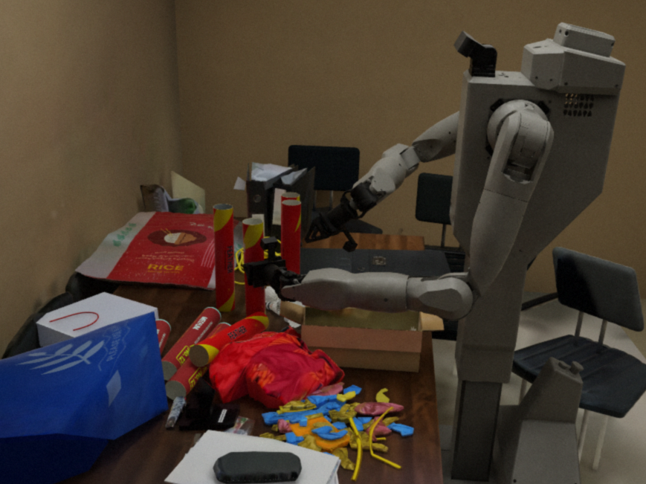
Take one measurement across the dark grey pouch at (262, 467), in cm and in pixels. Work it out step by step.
Actual size ≈ 18.3 cm
Endpoints: (212, 467), (301, 467)
Size in pixels = 301 - 212 = 89 px
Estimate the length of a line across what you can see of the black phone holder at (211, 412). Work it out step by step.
Actual size ≈ 12.9 cm
Endpoints: (187, 402), (235, 423)
Size in pixels = √((235 - 187)² + (423 - 402)²) = 52 px
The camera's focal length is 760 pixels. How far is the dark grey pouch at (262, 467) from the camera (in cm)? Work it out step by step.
Distance = focal length × actual size / size in pixels = 760 × 18.3 / 89 = 156.3 cm
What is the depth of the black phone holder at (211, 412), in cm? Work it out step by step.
Distance = focal length × actual size / size in pixels = 760 × 12.9 / 52 = 188.5 cm
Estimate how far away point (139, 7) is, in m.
3.451
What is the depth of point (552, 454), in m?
2.331
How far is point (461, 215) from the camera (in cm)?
208.6
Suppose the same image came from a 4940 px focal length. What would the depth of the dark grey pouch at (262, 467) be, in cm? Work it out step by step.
Distance = focal length × actual size / size in pixels = 4940 × 18.3 / 89 = 1015.8 cm
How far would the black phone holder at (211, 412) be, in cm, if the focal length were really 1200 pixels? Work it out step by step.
Distance = focal length × actual size / size in pixels = 1200 × 12.9 / 52 = 297.7 cm
